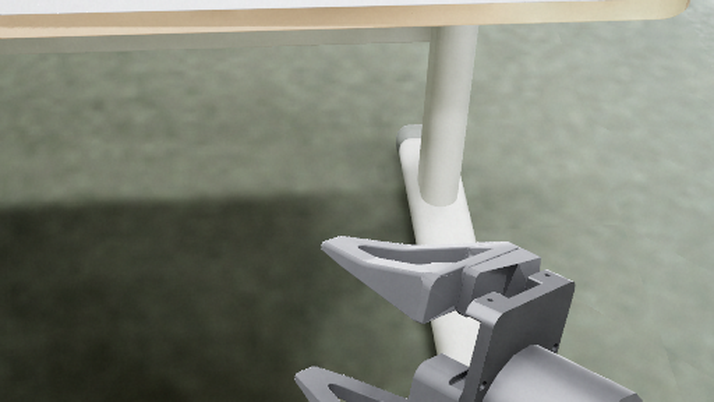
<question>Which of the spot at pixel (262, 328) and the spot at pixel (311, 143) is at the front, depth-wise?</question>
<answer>the spot at pixel (262, 328)</answer>
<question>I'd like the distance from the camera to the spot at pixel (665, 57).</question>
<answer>5.5 feet</answer>
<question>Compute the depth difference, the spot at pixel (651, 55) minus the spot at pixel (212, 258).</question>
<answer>1.0 feet</answer>
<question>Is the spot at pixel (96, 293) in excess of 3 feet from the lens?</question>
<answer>yes</answer>
